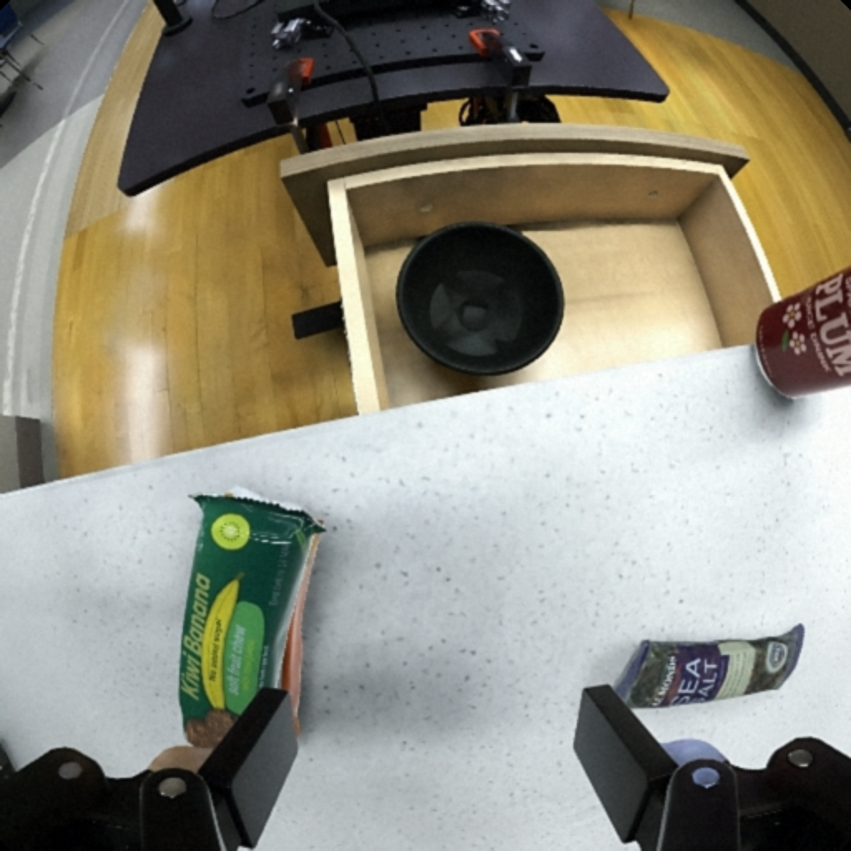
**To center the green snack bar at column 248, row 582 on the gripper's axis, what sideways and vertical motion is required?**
0.064 metres to the left, 0.023 metres up.

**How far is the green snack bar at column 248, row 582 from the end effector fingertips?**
About 0.077 metres.

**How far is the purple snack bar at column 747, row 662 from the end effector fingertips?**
About 0.195 metres.

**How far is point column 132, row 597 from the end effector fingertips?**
About 0.189 metres.

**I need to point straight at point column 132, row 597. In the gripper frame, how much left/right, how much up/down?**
0.167 metres to the left, 0.015 metres down.

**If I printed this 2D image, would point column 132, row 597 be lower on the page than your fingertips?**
No.

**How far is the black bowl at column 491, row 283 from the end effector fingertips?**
About 0.310 metres.

